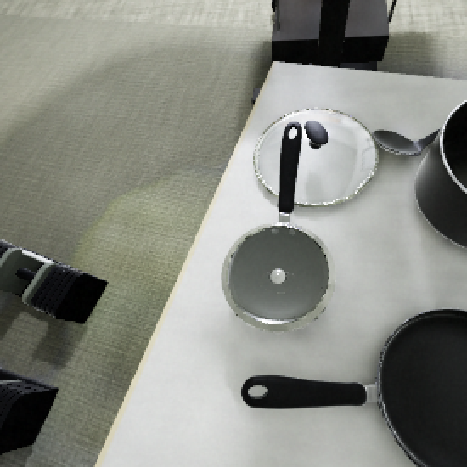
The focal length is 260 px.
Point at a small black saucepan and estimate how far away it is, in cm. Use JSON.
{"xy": [289, 162], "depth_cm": 38.0}
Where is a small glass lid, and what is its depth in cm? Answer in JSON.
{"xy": [260, 291], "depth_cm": 34.2}
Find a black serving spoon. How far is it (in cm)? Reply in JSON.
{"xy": [391, 143], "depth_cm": 47.3}
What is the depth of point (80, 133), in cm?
122.4
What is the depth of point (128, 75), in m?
1.334
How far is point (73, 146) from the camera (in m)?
1.197
